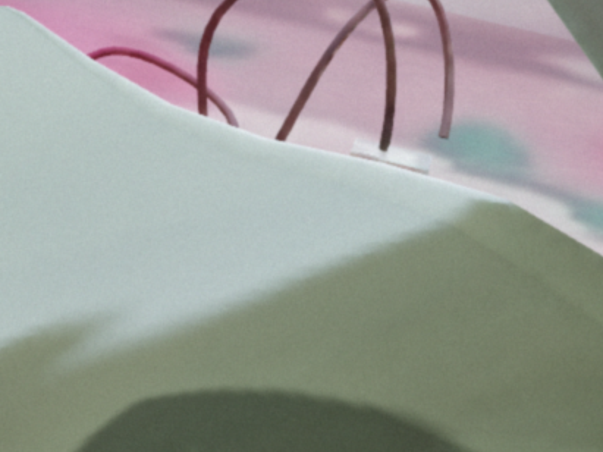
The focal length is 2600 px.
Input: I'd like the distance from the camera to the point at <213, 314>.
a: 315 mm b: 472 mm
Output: a: 315 mm
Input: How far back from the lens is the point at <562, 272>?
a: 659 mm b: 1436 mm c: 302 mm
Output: c: 302 mm
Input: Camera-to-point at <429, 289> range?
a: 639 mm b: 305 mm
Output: b: 305 mm
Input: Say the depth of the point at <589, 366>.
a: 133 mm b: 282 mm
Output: b: 282 mm
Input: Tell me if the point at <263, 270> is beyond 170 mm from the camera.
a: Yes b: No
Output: a: Yes
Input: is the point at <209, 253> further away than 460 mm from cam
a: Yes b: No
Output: b: No
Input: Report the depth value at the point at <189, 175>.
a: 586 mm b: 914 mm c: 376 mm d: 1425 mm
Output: c: 376 mm
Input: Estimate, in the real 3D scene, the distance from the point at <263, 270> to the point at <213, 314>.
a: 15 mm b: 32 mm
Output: a: 15 mm
